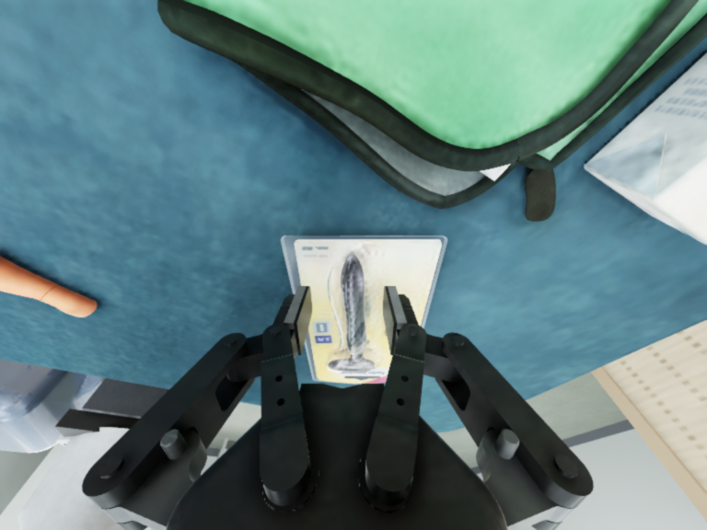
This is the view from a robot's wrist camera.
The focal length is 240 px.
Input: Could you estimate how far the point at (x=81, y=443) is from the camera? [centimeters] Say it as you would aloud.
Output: Thirty-two centimetres.
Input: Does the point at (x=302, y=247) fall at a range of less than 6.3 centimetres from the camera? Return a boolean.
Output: False
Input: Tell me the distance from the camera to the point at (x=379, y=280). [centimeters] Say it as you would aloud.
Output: Seventeen centimetres.
